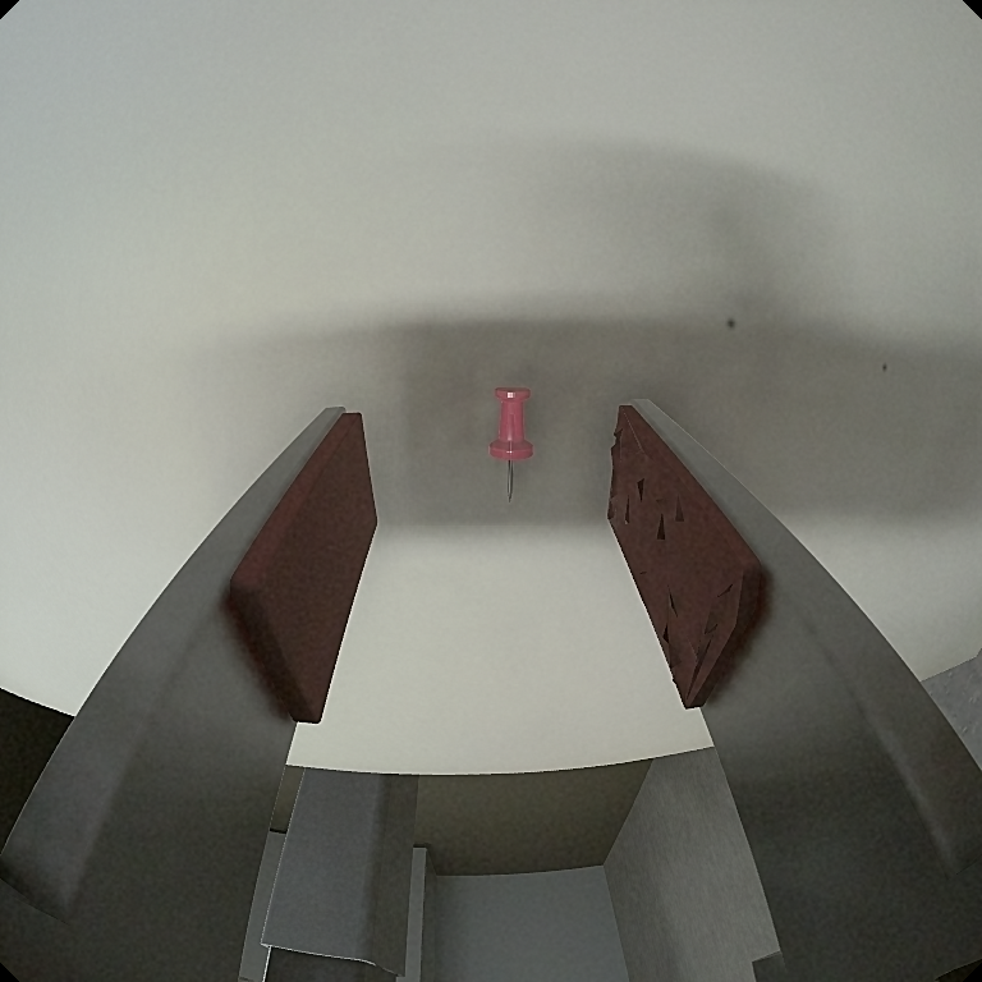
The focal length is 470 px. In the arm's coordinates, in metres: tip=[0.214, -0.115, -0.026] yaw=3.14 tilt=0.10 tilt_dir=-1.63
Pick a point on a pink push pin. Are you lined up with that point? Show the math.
Pink push pin: pixel (514, 437)
Spot straight below the gripper: (486, 434)
Gap right in the picture ≈ 0.006 m
Gap up in the picture ≈ 0.000 m
Picture right, in the arm's axes = (cos(yaw), sin(yaw)) = (cos(3.14), sin(3.14)) = (-1.000, 0.002)
Picture up, in the arm's axes = (-sin(yaw), cos(yaw)) = (-0.002, -1.000)
Move = gap right × picture right + gap up × picture up = 0.006 × (-1.000, 0.002) + 0.000 × (-0.002, -1.000) = (-0.006, 0.000) m
Goal = tip + move = (0.214, -0.115) + (-0.006, 0.000) = (0.208, -0.115) m
Distance to move = √((-0.006)² + 0.000²) = 0.006 m
Lined up (within 0.02 m)? 0.006 < 0.02, so yes
